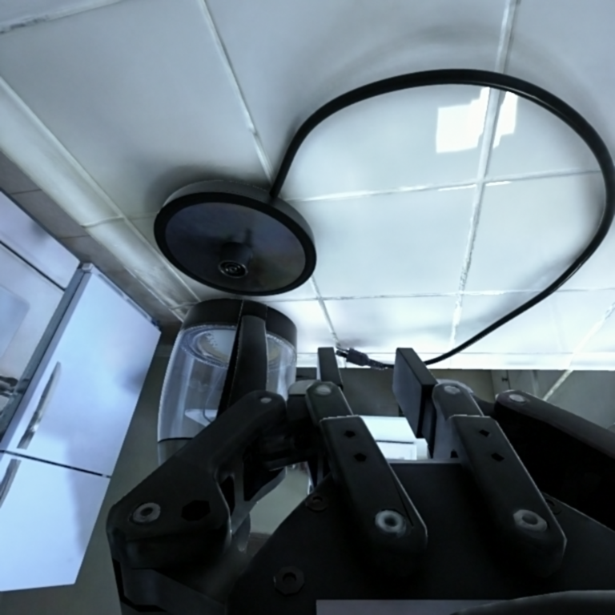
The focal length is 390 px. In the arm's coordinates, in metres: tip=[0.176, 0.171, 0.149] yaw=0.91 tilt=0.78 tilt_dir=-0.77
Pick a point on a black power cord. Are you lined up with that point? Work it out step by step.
Black power cord: pixel (500, 79)
Going straight down, the gripper lands at: (371, 126)
Offset right in the image ≈ 0.060 m
Offset up in the image ≈ 0.049 m
Image right, in the arm's axes = (cos(yaw), sin(yaw)) = (cos(0.91), sin(0.91)) = (0.614, 0.790)
Image up, in the arm's axes = (-sin(yaw), cos(yaw)) = (-0.790, 0.614)
Move = offset right × image right + offset up × image up = 0.060 × (0.614, 0.790) + 0.049 × (-0.790, 0.614) = (-0.002, 0.077) m
New position = tip + move = (0.176, 0.171) + (-0.002, 0.077) = (0.174, 0.248) m
Length of the move = √((-0.002)² + 0.077²) = 0.077 m
Lined up (within 0.02 m)? 0.077 ≥ 0.02, so no
